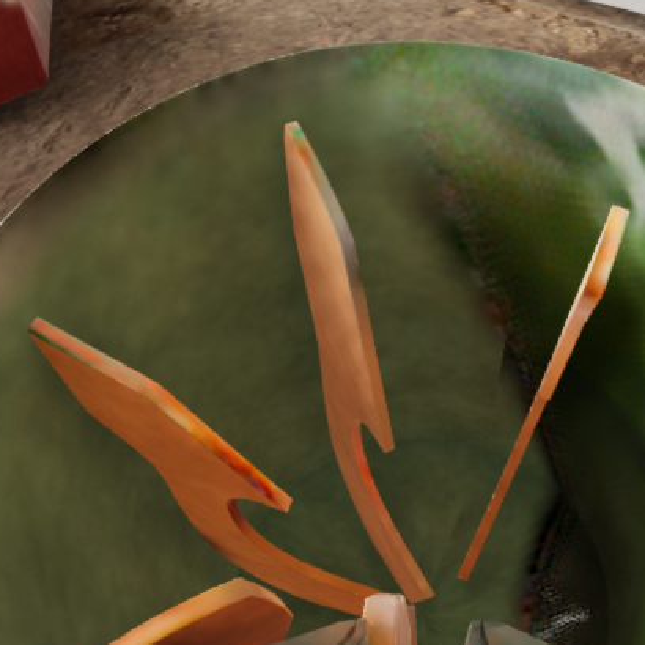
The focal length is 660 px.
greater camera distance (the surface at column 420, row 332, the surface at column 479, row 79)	surface at column 420, row 332
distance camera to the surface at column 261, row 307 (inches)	7
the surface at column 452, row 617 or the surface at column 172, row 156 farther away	surface at column 452, row 617
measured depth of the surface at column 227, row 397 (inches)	7
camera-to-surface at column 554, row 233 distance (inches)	6
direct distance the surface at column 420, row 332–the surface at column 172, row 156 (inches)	4
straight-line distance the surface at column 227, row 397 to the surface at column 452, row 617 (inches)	4
